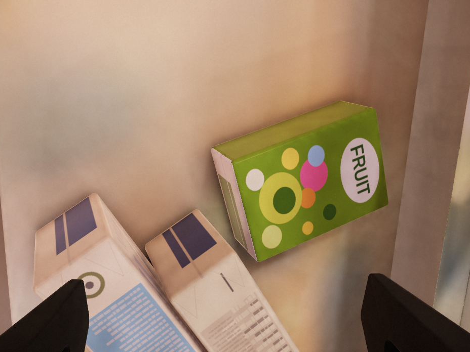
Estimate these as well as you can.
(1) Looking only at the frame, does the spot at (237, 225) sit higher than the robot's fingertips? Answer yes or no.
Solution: Yes
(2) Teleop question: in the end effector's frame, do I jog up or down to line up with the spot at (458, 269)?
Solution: down
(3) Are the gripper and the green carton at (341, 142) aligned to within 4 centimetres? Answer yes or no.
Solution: No
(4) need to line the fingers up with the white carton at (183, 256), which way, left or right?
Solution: left
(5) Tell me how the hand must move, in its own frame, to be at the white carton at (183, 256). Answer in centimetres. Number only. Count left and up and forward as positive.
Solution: [1.8, -7.6, 10.7]
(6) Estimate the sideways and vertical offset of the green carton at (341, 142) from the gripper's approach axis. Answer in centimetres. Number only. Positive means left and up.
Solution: [-6.9, -3.2]
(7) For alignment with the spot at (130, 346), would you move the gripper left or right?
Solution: left
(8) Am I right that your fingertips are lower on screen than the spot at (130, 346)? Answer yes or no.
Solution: No
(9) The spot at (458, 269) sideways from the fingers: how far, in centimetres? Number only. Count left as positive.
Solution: -10.5
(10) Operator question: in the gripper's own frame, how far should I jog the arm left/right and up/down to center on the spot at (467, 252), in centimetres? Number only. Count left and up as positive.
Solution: [-10.6, -4.6]
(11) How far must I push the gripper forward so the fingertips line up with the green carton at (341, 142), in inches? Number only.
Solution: 5.9
